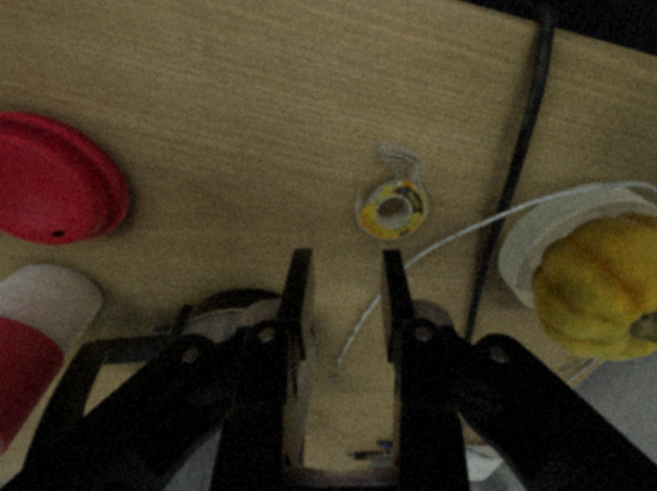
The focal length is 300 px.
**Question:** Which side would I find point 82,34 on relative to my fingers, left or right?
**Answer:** For point 82,34, it's left.

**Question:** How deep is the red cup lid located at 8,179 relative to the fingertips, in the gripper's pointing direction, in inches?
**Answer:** 3.2 inches ahead.

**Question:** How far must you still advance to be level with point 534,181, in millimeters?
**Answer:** Approximately 135 millimeters.

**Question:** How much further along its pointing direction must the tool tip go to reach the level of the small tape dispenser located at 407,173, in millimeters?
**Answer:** About 106 millimeters, forward only.

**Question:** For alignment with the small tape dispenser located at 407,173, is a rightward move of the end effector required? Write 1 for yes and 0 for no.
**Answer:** 1

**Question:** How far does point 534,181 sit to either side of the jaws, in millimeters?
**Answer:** 154 millimeters right or so.

